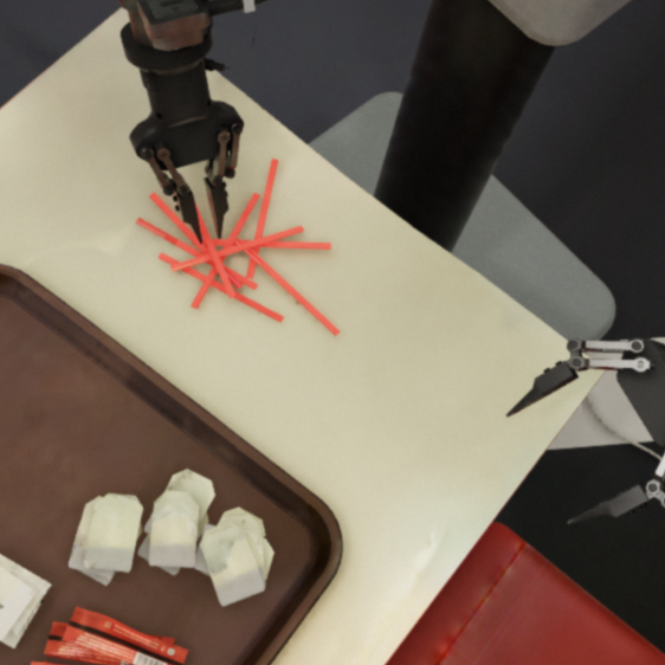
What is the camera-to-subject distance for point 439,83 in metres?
0.96

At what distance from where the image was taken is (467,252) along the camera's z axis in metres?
1.57

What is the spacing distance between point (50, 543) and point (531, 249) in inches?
40.43

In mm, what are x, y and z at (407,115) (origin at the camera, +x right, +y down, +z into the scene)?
(82, -238, 1051)

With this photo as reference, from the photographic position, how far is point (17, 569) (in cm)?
74.4

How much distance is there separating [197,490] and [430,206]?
1.672 ft

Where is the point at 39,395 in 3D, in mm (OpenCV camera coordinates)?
(-252, 54, 824)

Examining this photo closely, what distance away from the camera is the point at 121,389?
0.83 metres

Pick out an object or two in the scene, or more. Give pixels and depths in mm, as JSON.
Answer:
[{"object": "red stirrer", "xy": [228, 285], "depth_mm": 860}, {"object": "tea bag", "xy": [236, 576], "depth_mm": 764}]

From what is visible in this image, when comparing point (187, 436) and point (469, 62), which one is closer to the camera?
point (187, 436)

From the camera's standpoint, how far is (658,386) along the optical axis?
667 millimetres

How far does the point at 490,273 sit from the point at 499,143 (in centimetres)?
52.8

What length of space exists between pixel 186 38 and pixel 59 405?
33.5 cm

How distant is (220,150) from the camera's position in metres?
0.80

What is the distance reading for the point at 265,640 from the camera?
0.76 meters

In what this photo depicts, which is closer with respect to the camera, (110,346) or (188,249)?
(110,346)

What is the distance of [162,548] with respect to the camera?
772 mm
